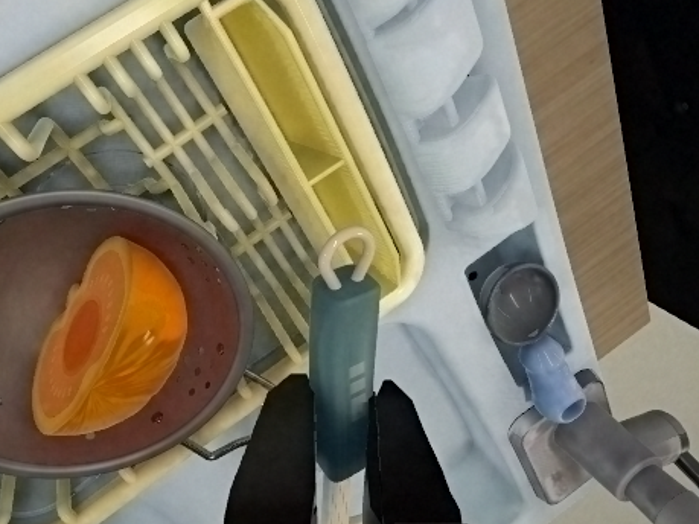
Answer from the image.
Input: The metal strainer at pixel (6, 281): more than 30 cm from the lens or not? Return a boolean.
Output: false
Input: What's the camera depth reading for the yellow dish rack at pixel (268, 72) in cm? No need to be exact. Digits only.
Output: 17
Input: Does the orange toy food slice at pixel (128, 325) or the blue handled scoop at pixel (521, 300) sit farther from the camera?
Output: blue handled scoop
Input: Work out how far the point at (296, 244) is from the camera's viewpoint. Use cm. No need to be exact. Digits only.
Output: 22
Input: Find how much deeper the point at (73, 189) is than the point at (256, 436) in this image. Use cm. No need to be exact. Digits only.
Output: 2
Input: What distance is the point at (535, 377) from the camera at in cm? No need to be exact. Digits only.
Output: 25
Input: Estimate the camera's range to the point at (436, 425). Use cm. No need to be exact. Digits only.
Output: 36
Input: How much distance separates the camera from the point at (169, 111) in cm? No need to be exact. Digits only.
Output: 20
